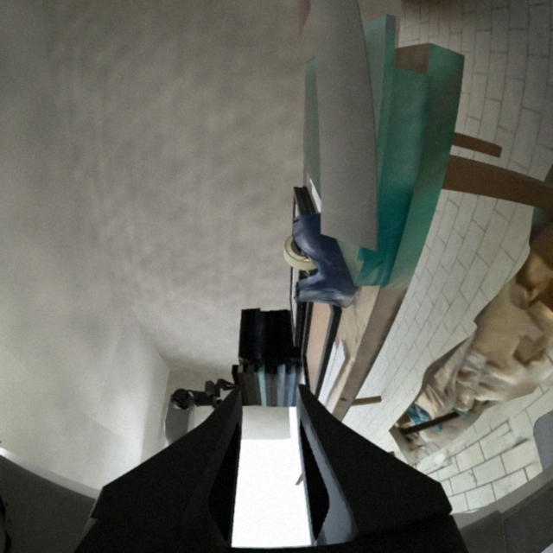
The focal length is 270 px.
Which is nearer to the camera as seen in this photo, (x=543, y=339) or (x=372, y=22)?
(x=372, y=22)

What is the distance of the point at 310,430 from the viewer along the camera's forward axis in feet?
0.23

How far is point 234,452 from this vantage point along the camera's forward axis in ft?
0.29

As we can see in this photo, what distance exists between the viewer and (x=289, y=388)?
1.30 metres

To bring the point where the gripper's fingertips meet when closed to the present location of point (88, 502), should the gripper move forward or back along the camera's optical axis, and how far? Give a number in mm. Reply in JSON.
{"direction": "forward", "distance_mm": 83}

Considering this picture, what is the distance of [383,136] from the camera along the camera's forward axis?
21.0cm

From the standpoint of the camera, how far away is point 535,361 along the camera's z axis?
1.984 ft

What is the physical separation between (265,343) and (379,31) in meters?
1.26

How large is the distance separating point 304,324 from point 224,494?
1046 millimetres

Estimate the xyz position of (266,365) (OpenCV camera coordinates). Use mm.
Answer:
(-47, 419, 1241)

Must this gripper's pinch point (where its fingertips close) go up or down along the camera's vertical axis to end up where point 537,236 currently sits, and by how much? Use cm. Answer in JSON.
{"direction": "up", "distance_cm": 15.3}

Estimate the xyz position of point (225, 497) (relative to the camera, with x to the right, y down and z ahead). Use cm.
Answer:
(-1.8, 7.8, 7.3)

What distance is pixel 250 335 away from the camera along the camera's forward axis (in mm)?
1324

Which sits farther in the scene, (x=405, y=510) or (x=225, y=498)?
(x=225, y=498)

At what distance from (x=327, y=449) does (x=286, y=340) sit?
127.6 cm

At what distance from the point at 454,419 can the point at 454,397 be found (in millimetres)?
183

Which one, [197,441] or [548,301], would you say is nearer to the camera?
[197,441]

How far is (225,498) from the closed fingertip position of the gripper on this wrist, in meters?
0.05

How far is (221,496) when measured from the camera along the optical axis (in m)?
0.07

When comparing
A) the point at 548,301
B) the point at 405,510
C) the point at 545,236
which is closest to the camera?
the point at 405,510

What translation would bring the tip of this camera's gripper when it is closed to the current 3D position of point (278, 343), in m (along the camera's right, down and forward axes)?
(0.014, 0.272, 1.182)

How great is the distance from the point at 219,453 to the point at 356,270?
29.4 cm

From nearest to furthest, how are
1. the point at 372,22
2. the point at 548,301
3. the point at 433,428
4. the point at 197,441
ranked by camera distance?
the point at 197,441
the point at 372,22
the point at 548,301
the point at 433,428

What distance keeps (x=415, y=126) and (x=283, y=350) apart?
1.16m

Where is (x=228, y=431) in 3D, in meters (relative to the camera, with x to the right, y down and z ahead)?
(-0.015, 0.049, 0.076)

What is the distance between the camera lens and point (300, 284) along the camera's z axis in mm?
464

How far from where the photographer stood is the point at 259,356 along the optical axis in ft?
4.07
